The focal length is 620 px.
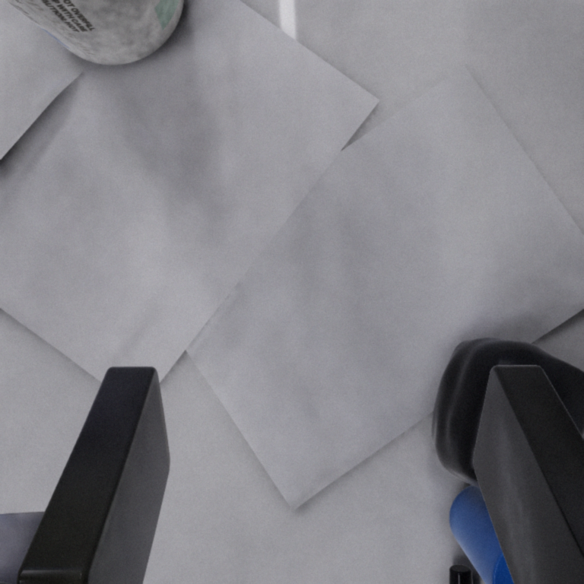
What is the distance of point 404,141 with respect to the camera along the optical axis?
0.262 meters

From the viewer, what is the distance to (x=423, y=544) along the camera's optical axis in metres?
0.260

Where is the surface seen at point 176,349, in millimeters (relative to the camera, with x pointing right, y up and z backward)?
(-49, -24, -260)

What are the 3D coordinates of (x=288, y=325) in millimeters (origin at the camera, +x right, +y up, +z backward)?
(-1, -14, -261)

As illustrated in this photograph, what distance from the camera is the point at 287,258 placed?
10.28 inches

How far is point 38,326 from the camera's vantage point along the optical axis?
10.23 inches

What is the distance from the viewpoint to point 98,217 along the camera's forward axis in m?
0.262

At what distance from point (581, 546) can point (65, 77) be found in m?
0.262

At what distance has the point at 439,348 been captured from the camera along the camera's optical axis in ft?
0.852

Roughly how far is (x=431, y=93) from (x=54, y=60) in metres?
0.161

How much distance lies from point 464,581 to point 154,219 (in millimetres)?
195

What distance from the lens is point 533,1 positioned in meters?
0.264

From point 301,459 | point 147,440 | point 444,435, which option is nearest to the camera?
point 147,440

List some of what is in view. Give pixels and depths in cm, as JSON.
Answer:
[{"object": "paper napkin", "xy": [468, 196], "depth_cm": 26.1}]

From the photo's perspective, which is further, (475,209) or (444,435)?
(475,209)

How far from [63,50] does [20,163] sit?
0.170 ft

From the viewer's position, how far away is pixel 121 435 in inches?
3.11

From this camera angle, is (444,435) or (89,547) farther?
(444,435)
